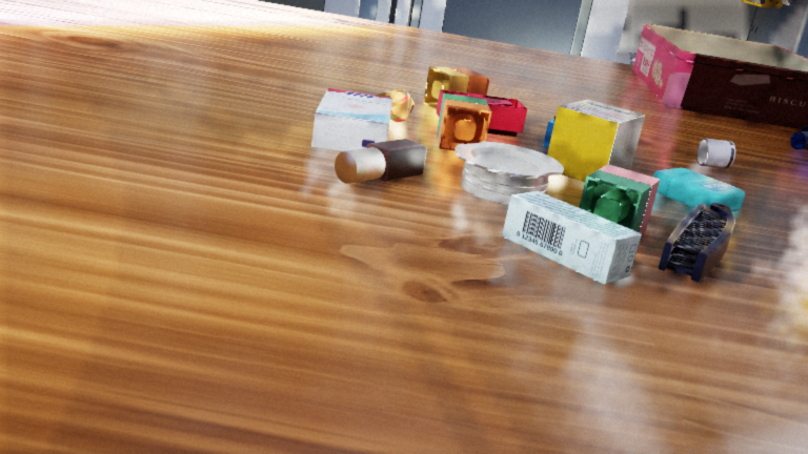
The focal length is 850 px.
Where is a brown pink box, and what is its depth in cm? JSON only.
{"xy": [752, 89], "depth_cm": 87.8}
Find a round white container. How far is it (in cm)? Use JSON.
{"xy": [523, 168], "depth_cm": 51.3}
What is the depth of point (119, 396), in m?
0.26
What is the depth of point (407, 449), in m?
0.26
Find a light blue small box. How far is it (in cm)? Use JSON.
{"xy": [589, 232], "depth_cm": 41.0}
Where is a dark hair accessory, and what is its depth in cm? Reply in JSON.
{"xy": [691, 238], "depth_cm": 45.2}
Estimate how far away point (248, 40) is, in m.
0.87
